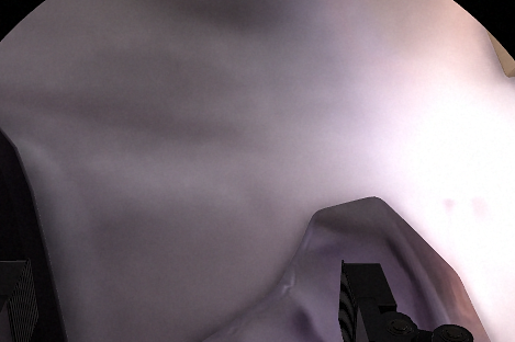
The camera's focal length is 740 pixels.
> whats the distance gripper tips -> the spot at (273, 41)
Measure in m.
Measured at the fingertips, my distance to the spot at (273, 41) is 0.25 meters.
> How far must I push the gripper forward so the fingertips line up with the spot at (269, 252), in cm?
Only counting the approach direction, the spot at (269, 252) is forward of the fingertip plane by 16 centimeters.
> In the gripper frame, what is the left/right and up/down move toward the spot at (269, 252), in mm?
In the gripper's own frame, pointing the fingers straight at the spot at (269, 252) calls for a shift of 32 millimeters right and 93 millimeters down.
